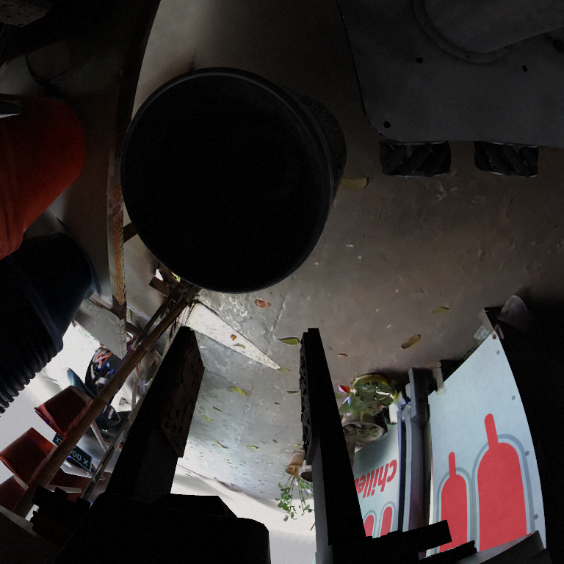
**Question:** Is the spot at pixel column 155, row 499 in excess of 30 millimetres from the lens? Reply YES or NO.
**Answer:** YES

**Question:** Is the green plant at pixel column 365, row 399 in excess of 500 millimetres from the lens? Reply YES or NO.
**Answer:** YES

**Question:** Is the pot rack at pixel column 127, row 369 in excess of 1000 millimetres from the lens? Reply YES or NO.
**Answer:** NO

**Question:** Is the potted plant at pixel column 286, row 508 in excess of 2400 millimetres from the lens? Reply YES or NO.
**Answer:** NO

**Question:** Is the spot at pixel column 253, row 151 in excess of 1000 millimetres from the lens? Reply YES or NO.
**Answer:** NO

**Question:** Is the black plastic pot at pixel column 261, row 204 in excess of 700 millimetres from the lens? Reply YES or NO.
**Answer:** NO

